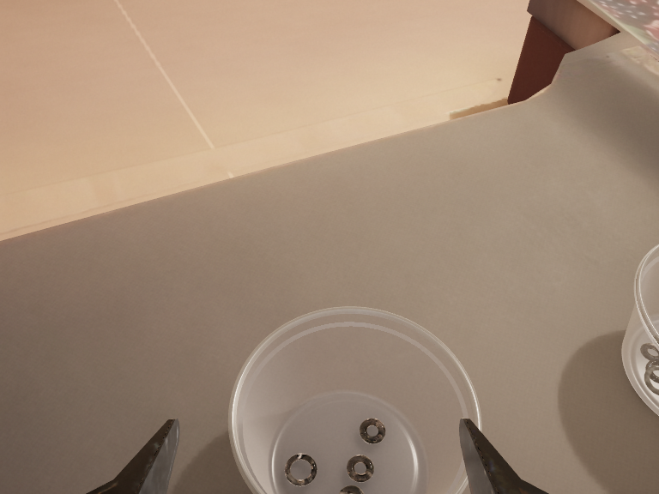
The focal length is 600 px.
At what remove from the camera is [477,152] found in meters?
0.510

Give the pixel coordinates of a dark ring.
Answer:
(362, 430)

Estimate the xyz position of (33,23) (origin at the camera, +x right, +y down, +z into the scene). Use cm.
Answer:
(-47.8, -36.0, 96.6)

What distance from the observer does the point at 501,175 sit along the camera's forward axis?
1.609 ft

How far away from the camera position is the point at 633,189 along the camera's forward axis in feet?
1.582

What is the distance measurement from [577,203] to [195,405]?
324 mm

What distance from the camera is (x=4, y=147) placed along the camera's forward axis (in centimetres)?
76.0

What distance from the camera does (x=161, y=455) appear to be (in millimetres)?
145

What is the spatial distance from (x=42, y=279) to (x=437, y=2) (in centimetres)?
86.9

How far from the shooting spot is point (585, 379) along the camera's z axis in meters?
0.366

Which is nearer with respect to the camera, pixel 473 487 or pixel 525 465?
pixel 473 487

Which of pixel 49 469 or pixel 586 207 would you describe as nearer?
pixel 49 469

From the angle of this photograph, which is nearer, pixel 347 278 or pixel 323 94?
pixel 347 278

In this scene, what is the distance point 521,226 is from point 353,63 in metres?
0.537

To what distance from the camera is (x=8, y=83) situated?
853 mm

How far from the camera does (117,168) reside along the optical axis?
73.8 centimetres

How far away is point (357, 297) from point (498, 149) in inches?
7.98

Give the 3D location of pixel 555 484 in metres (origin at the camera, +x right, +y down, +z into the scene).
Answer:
(0.122, 0.128, 0.323)
